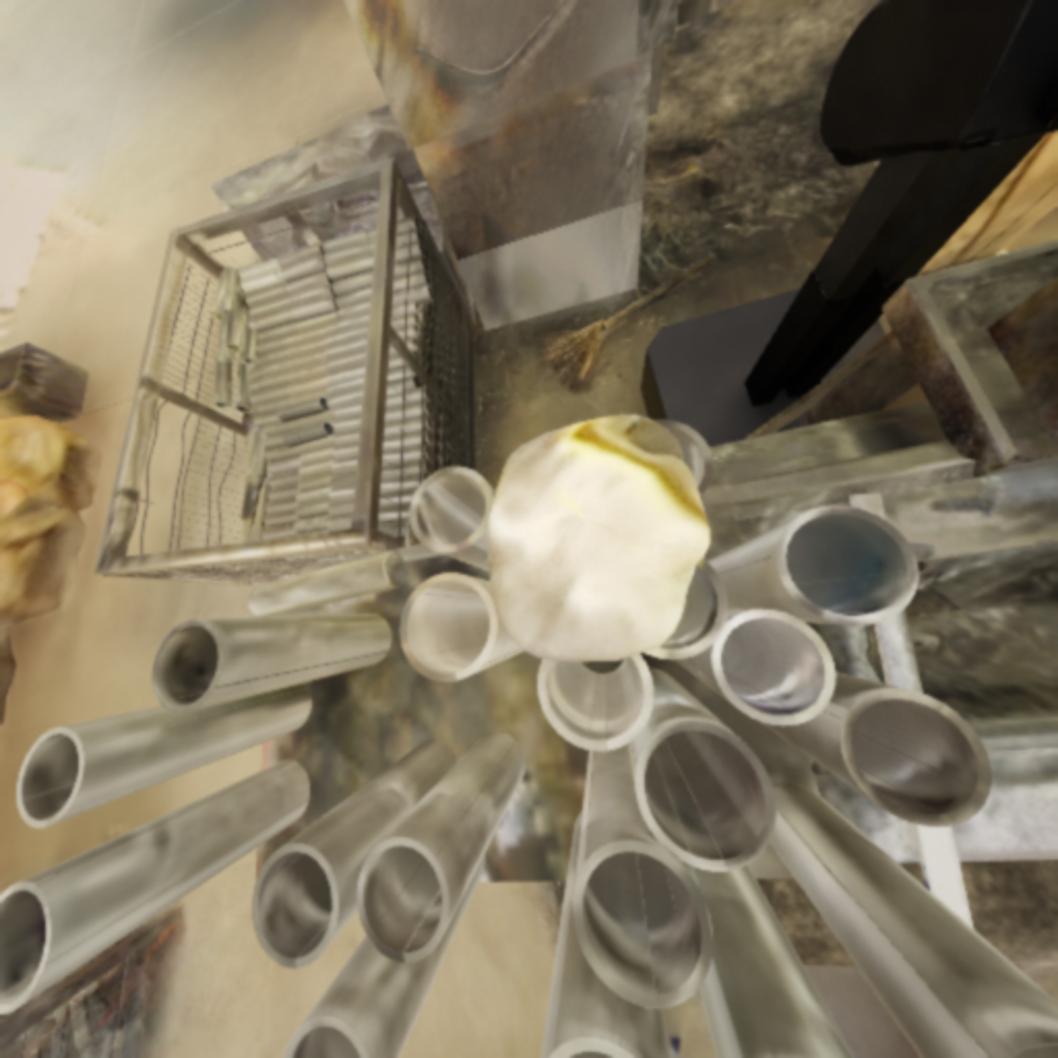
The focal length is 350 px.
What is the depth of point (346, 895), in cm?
17.8
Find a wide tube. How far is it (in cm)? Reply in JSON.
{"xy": [815, 554], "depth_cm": 19.6}
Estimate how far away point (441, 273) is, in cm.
119.0
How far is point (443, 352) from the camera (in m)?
1.144
